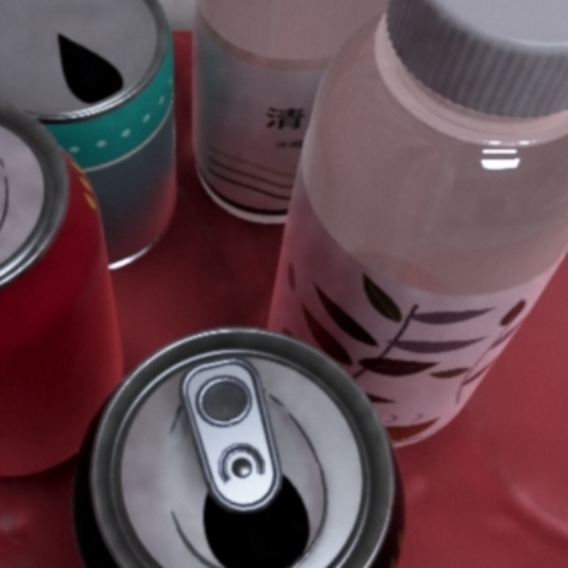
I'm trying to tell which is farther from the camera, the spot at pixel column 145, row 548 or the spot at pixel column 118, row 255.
I think the spot at pixel column 118, row 255.

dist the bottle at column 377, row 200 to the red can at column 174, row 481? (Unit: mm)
Roughly 67 mm.

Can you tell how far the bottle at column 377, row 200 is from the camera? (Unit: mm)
Estimated at 183 mm.

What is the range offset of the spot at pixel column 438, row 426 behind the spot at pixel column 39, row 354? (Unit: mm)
Roughly 73 mm farther from the camera.

